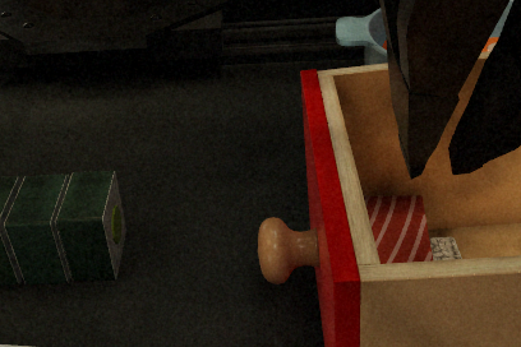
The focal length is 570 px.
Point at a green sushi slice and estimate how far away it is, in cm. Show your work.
Pixel: (31, 235)
Endpoints: (35, 176), (39, 284)
Span in pixels = √((39 - 35)² + (284 - 176)²) = 108 px
Real span ≈ 5.0 cm
Depth = focal length · real span / span in pixels = 570 · 5.0 / 108 = 26.4 cm
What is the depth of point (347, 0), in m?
0.528
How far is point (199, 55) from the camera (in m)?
0.407
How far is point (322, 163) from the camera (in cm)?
17.3
